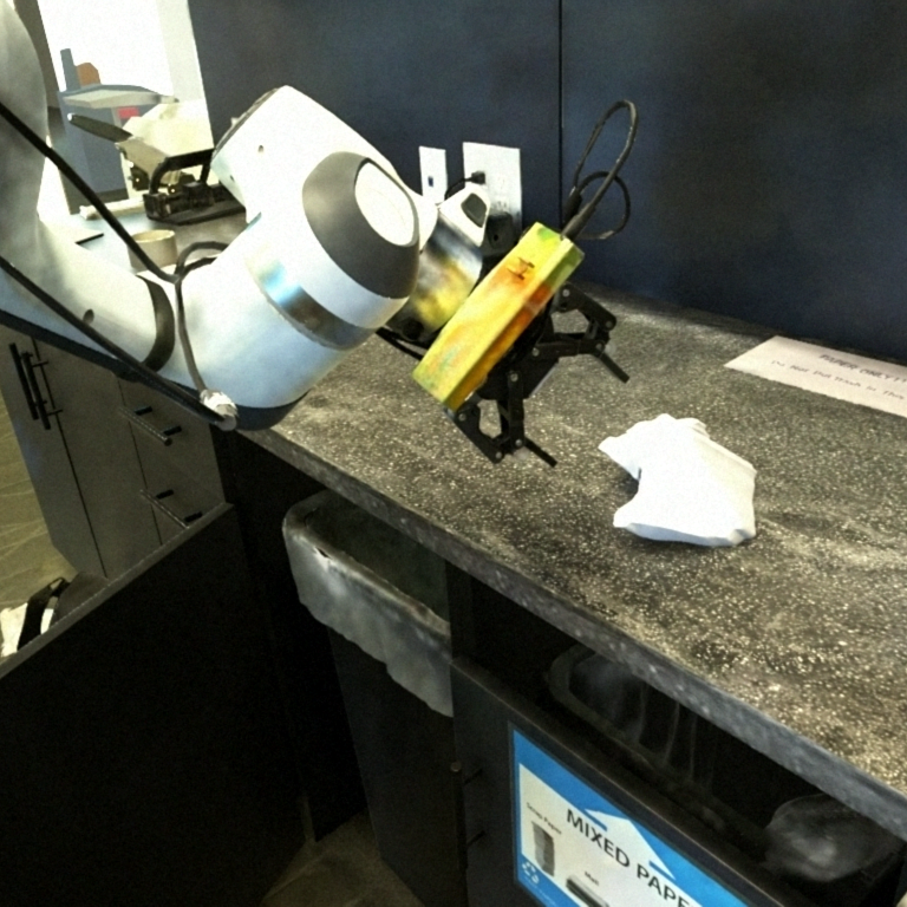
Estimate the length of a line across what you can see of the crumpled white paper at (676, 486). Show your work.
True size ~ 10.7 cm
Edges: (675, 540), (679, 420)
Apparent size = sqrt((679 - 675)**2 + (540 - 420)**2) = 120 px
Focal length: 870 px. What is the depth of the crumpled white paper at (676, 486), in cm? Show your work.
Depth = focal length * true size / apparent size = 870 * 10.7 / 120 = 77.6 cm
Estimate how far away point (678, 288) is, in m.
1.27
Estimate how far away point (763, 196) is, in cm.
112.0
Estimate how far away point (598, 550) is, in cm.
72.7
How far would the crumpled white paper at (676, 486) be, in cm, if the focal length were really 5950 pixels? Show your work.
Depth = focal length * true size / apparent size = 5950 * 10.7 / 120 = 530.5 cm
